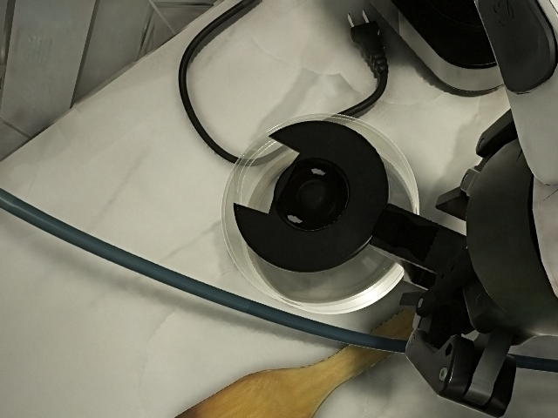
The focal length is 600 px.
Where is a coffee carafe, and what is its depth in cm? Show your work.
Location: (310, 178)
Edges: (261, 134), (384, 295)
Apparent size = √((384 - 261)² + (295 - 134)²) = 203 px
Physical size ≈ 12.7 cm
Distance from the camera = focal length · physical size / apparent size = 600 · 12.7 / 203 = 37.5 cm
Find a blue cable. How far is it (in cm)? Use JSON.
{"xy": [172, 279], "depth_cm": 31.6}
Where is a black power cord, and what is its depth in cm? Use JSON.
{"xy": [364, 37], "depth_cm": 46.7}
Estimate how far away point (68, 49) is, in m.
0.46
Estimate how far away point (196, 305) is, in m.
0.44
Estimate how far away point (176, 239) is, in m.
0.46
